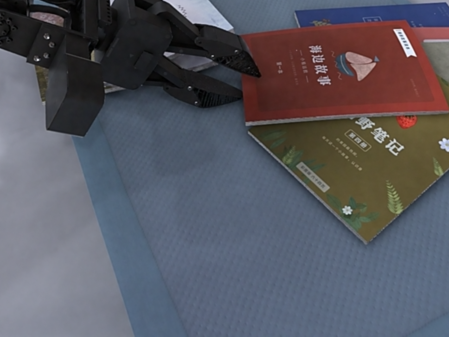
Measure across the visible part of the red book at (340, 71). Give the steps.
Real size ≈ 22.0 cm
Opposite edges: (241, 78), (431, 66)
Size in pixels = √((431 - 241)² + (78 - 66)²) = 190 px
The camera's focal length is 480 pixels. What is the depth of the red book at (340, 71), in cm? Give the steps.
Distance from the camera = focal length × real size / size in pixels = 480 × 22.0 / 190 = 55.6 cm
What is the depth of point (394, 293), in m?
0.404
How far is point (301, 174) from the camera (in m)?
0.474
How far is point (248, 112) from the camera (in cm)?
51.9
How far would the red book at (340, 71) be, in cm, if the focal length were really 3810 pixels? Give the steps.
Distance from the camera = focal length × real size / size in pixels = 3810 × 22.0 / 190 = 441.2 cm
